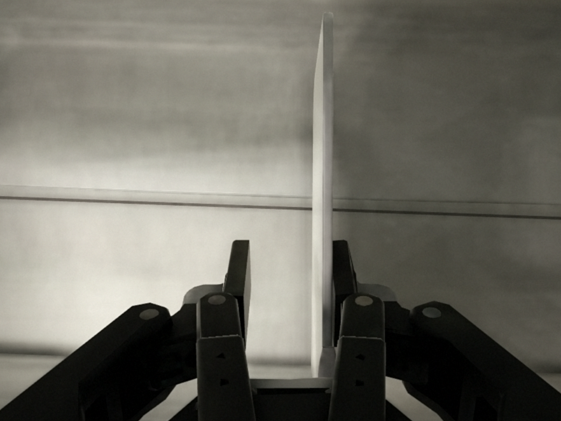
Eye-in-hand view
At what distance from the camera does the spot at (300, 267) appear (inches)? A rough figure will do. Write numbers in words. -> eleven inches
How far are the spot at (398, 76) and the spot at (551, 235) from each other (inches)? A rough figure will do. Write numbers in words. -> four inches
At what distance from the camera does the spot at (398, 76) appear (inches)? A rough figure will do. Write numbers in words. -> eleven inches
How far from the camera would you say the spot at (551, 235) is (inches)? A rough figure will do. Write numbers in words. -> eleven inches
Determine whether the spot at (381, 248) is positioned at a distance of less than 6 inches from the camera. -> no
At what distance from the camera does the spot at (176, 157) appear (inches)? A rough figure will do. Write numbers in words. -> eleven inches
